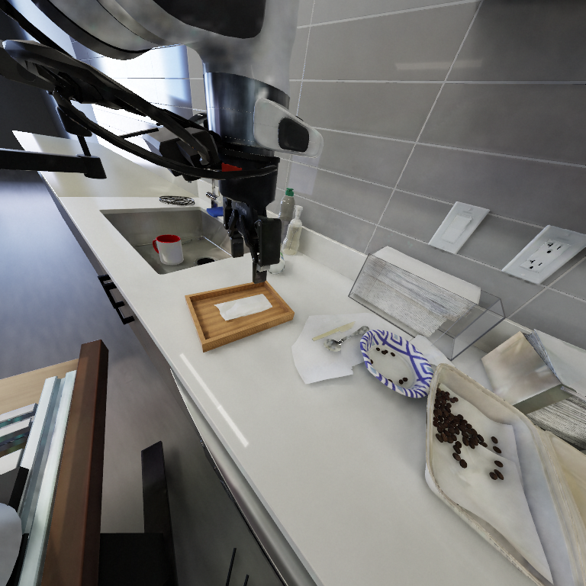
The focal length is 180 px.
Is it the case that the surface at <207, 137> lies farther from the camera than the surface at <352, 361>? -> no
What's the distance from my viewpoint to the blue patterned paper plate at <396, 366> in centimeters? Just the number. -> 40.4
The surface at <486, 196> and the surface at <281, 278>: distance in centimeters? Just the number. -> 54.3
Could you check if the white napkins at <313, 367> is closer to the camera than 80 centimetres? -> yes
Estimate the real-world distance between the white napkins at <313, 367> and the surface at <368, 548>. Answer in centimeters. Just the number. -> 21.4
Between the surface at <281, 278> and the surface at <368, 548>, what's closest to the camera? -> surface at <368, 548>
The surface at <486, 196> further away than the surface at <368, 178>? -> no
